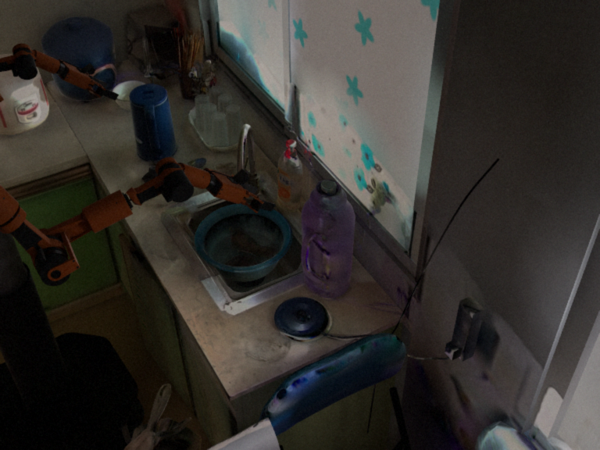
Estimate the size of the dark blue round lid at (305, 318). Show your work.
Physical size ≈ 16.1 cm
Edges: (274, 318), (328, 318)
Apparent size = 328 - 274 = 54 px
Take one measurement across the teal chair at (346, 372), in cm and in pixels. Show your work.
Physical size ≈ 43.4 cm
Edges: (259, 417), (403, 343)
Apparent size = √((403 - 259)² + (417 - 343)²) = 162 px
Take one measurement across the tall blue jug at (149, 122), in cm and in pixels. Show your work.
Physical size ≈ 13.8 cm
Edges: (133, 125), (171, 119)
Apparent size = √((171 - 133)² + (125 - 119)²) = 38 px
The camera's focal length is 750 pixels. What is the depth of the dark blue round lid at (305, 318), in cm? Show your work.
Depth = focal length × physical size / apparent size = 750 × 16.1 / 54 = 223.6 cm
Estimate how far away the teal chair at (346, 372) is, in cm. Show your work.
Depth = focal length × physical size / apparent size = 750 × 43.4 / 162 = 200.9 cm
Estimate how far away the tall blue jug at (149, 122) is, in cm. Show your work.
Depth = focal length × physical size / apparent size = 750 × 13.8 / 38 = 272.4 cm
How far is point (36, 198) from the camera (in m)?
2.813
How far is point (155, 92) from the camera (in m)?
2.674
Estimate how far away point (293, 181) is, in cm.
247.2
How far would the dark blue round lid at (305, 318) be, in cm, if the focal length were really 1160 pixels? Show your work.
Depth = focal length × physical size / apparent size = 1160 × 16.1 / 54 = 345.9 cm
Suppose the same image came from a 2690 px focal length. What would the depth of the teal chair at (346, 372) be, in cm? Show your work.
Depth = focal length × physical size / apparent size = 2690 × 43.4 / 162 = 720.7 cm
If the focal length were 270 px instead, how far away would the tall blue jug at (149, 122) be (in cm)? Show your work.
Depth = focal length × physical size / apparent size = 270 × 13.8 / 38 = 98.1 cm
